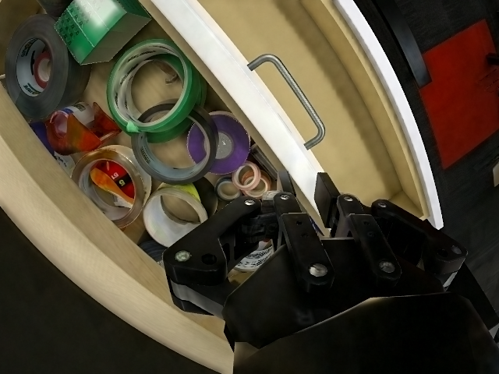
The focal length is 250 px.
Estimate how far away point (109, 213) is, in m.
0.297
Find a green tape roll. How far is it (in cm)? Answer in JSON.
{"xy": [174, 118], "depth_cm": 21.1}
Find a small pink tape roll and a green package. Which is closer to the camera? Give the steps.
Small pink tape roll: pixel (236, 182), depth ≈ 30.3 cm
Green package: pixel (104, 32), depth ≈ 18.0 cm
Depths: 18.0 < 30.3
Closer: green package
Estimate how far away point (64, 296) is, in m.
0.196
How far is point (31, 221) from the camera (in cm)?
17.8
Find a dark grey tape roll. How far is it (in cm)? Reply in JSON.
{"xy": [203, 167], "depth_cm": 26.5}
